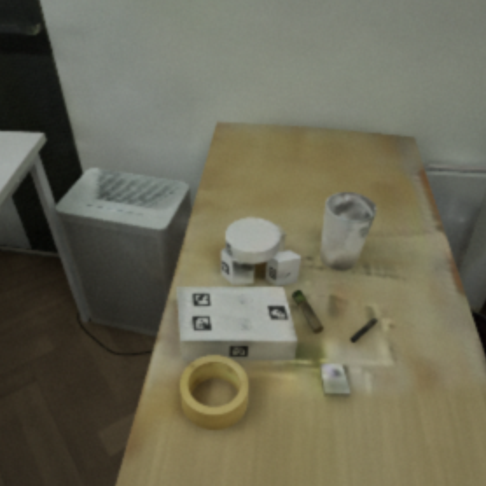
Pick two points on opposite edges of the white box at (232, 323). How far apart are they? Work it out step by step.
Real size ~ 18.5 cm
Edges: (178, 323), (293, 323)
Size in the image = 293 - 178 = 115 px
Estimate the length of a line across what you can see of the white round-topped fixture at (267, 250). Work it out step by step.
Real size ~ 13.1 cm
Edges: (222, 249), (293, 252)
Size in the image = sqrt((293 - 222)**2 + (252 - 249)**2) = 71 px
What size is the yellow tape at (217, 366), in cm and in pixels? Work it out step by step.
Real size ~ 10.8 cm
Edges: (214, 355), (214, 429)
Size in the image = 429 - 355 = 74 px
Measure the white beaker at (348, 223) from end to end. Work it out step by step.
Real size ~ 14.8 cm
Edges: (343, 270), (352, 192)
Size in the image = sqrt((352 - 343)**2 + (270 - 192)**2) = 79 px
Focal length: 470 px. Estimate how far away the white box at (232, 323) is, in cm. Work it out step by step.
Distance = focal length * real size / size in the image = 470 * 18.5 / 115 = 75.6 cm
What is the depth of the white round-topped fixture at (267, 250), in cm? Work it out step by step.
Distance = focal length * real size / size in the image = 470 * 13.1 / 71 = 86.7 cm
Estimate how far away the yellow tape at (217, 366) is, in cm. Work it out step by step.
Distance = focal length * real size / size in the image = 470 * 10.8 / 74 = 68.6 cm
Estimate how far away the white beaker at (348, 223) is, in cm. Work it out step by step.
Distance = focal length * real size / size in the image = 470 * 14.8 / 79 = 88.1 cm
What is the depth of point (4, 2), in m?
1.273
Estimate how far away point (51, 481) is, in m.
1.311
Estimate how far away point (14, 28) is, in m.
1.268
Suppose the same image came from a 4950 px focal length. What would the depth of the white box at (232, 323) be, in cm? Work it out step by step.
Distance = focal length * real size / size in the image = 4950 * 18.5 / 115 = 796.3 cm
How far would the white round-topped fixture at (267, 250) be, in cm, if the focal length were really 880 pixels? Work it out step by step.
Distance = focal length * real size / size in the image = 880 * 13.1 / 71 = 162.4 cm
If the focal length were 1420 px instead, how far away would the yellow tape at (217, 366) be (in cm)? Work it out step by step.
Distance = focal length * real size / size in the image = 1420 * 10.8 / 74 = 207.2 cm
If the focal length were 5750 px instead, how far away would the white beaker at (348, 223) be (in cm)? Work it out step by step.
Distance = focal length * real size / size in the image = 5750 * 14.8 / 79 = 1077.2 cm
